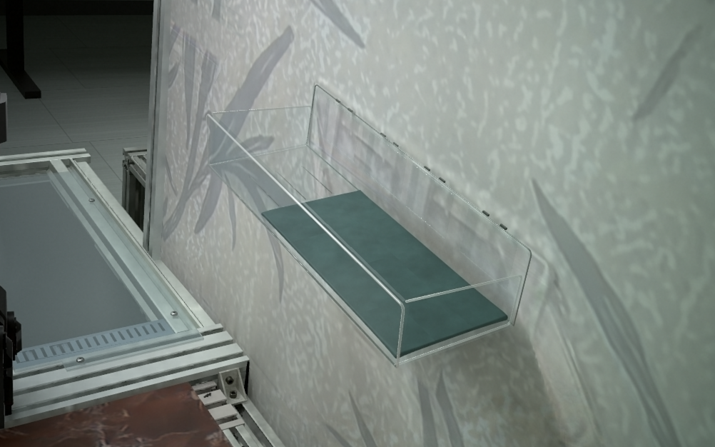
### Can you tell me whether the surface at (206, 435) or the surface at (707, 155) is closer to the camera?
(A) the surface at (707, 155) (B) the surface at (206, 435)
A

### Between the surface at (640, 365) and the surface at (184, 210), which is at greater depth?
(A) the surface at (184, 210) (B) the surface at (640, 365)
A

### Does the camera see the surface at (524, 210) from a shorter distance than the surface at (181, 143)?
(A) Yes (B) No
A

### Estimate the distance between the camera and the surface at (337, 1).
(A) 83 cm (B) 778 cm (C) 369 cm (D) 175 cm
A

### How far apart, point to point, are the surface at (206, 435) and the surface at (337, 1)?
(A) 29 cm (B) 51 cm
B

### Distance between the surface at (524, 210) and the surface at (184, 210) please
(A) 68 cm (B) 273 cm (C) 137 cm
A

